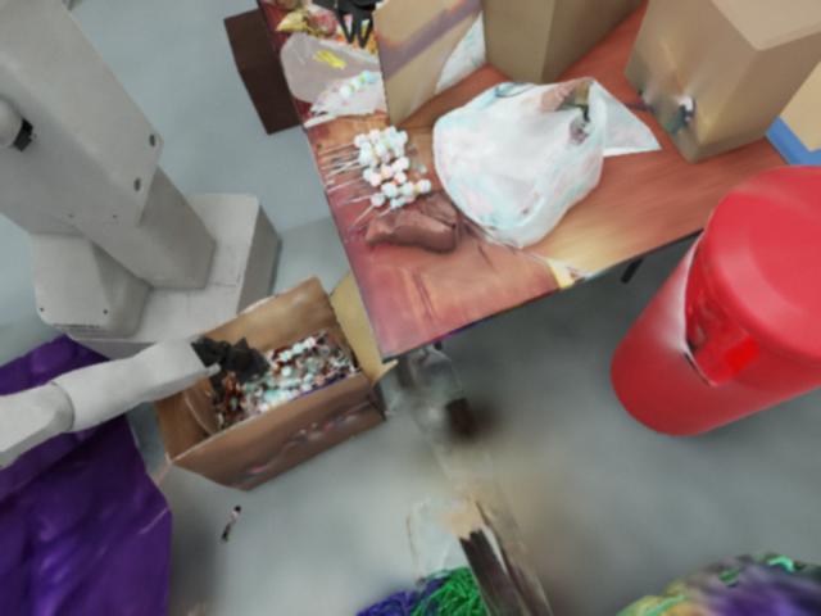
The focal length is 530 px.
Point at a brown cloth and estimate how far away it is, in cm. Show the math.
Position in the image: (425, 226)
Opposite edges: (369, 223), (457, 223)
Span in pixels = 457 - 369 = 88 px
True span: about 18.2 cm
Distance from the camera = focal length * true span / span in pixels = 530 * 18.2 / 88 = 109.6 cm
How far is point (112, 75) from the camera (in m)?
1.014
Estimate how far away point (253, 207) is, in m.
1.622
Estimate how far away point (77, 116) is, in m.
0.928
